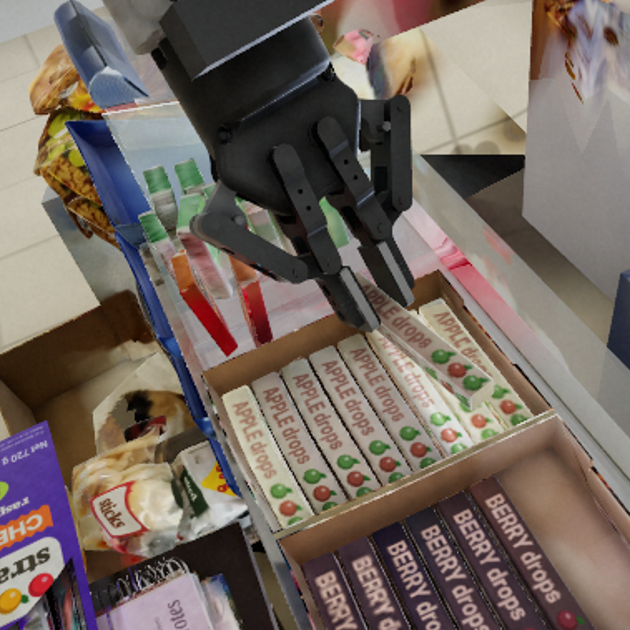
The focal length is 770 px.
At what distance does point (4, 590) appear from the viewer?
0.73 meters

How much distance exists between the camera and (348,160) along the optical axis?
378mm

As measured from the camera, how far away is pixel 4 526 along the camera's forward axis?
30.75 inches

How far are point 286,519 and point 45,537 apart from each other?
46.8cm

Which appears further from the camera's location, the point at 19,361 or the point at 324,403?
the point at 19,361

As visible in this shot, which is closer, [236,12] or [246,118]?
[236,12]

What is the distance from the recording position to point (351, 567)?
1.197 feet

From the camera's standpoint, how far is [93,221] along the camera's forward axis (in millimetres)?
835

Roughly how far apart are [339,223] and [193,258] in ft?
0.33

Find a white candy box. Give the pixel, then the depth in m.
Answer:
[399, 328], 0.394 m

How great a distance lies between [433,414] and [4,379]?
1.30 m

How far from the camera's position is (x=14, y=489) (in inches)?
31.85

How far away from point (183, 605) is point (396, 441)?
41.4 centimetres

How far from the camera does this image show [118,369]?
163.8cm

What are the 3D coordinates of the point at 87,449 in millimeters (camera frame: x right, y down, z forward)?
(-447, 264, 1513)

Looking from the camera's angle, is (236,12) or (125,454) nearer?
(236,12)

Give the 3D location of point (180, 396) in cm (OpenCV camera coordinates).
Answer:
(-25.4, 15.4, 145.6)

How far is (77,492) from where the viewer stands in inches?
33.83
